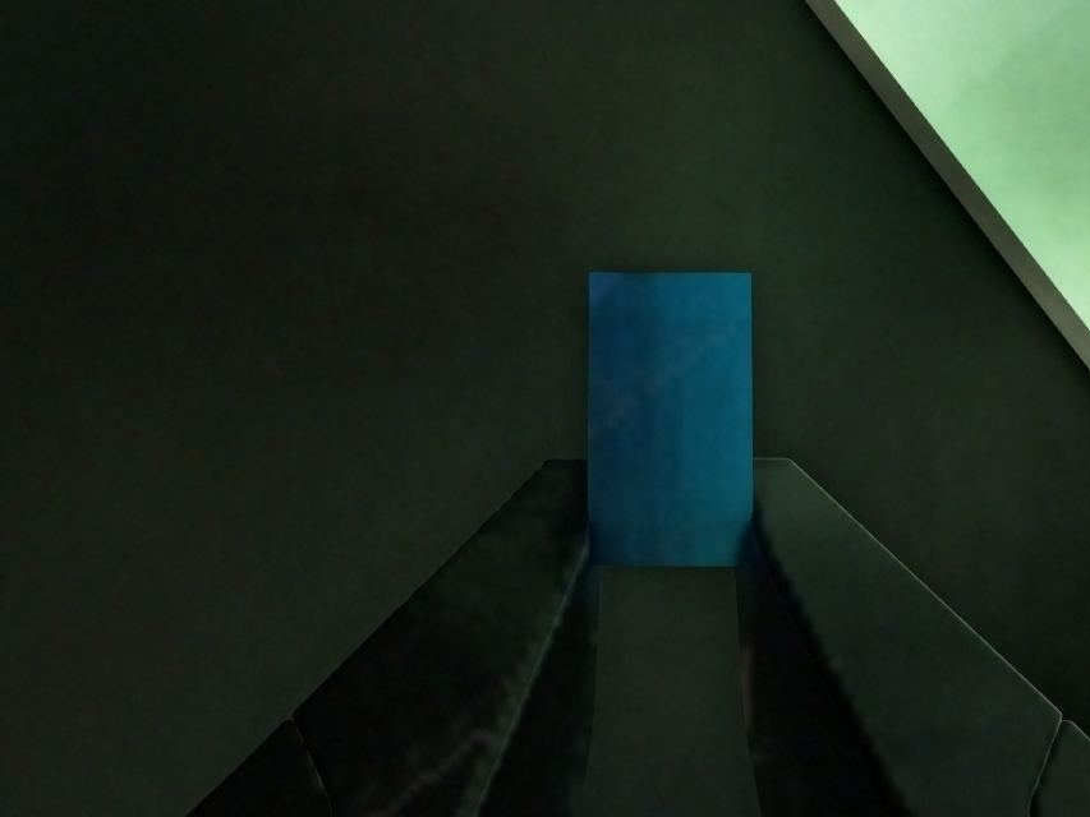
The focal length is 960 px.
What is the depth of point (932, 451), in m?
0.11
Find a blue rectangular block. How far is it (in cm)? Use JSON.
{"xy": [666, 419], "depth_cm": 6.8}
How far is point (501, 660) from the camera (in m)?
0.05
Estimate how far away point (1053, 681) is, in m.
0.11
